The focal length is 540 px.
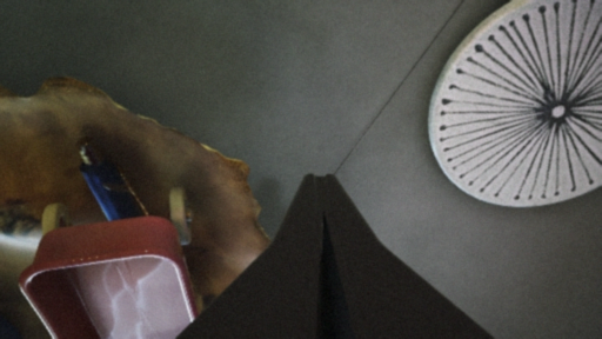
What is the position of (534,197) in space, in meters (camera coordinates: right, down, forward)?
(0.107, 0.013, 0.251)

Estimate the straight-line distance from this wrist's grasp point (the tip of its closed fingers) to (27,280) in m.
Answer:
0.108

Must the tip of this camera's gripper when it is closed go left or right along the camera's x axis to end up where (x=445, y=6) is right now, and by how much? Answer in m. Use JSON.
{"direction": "right", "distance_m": 0.050}

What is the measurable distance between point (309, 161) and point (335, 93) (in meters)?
0.035

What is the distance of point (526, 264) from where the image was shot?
0.288 meters

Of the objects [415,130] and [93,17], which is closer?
[93,17]

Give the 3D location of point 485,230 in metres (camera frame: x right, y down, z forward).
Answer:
(0.092, 0.030, 0.272)

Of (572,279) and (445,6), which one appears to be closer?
(445,6)

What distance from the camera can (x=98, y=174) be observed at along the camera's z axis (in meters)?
0.194

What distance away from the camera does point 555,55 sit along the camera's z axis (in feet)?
0.685

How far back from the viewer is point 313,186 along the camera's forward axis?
0.093 meters

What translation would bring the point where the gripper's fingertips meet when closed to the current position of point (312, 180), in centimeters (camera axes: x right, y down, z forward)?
(-0.2, -0.5, -0.7)

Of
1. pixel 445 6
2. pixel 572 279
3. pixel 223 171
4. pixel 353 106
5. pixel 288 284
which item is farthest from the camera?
pixel 572 279

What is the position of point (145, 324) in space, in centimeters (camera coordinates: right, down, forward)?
(-6.2, 6.2, 21.7)

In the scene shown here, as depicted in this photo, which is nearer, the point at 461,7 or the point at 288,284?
the point at 288,284

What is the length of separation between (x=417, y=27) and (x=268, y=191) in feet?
0.320

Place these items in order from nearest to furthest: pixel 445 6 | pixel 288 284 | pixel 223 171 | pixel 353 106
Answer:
pixel 288 284 < pixel 223 171 < pixel 445 6 < pixel 353 106

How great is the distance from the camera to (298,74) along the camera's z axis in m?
0.217

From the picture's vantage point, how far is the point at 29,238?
0.210 meters

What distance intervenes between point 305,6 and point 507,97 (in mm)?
89

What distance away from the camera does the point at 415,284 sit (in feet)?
0.208

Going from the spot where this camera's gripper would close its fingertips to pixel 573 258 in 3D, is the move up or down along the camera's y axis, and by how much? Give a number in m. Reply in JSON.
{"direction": "down", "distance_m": 0.040}

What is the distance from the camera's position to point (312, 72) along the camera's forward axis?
21.6 centimetres

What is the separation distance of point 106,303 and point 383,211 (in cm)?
13.0

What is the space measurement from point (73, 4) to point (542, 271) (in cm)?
25.9

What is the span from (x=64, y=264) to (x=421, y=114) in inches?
5.86

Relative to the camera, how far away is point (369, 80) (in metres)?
0.220
